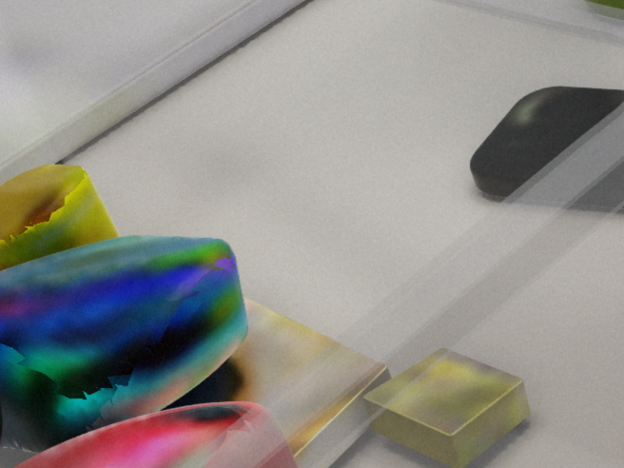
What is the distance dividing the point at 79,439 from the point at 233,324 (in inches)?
2.79

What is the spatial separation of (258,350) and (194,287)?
0.05 m

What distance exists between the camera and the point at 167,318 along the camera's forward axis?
54.1 centimetres

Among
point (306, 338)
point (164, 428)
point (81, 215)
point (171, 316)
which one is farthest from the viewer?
point (81, 215)

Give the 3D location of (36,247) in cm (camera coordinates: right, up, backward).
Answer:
(-7.3, -0.4, -62.3)

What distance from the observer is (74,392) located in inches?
21.44

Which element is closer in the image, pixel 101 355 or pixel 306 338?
pixel 101 355

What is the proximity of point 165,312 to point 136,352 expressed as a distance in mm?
11

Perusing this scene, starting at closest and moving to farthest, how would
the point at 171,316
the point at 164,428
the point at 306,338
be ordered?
the point at 164,428 → the point at 171,316 → the point at 306,338

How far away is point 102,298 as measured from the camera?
21.87 inches

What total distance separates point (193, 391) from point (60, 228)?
0.07 m

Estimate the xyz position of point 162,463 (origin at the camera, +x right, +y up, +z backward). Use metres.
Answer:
(-0.029, -0.045, -0.456)

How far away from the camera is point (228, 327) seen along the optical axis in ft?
1.81

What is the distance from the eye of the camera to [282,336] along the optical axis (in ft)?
1.92

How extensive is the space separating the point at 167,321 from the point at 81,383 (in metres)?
0.03

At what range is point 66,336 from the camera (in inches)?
21.85

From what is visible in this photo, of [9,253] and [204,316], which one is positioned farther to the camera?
[9,253]

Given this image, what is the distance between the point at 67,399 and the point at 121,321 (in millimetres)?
22

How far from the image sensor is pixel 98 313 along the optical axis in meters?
0.55

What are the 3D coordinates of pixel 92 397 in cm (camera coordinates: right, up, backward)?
(-5.1, -3.8, -54.2)

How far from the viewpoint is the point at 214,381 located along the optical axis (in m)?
0.58

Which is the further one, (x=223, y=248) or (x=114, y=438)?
(x=223, y=248)

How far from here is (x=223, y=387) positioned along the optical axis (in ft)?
1.89
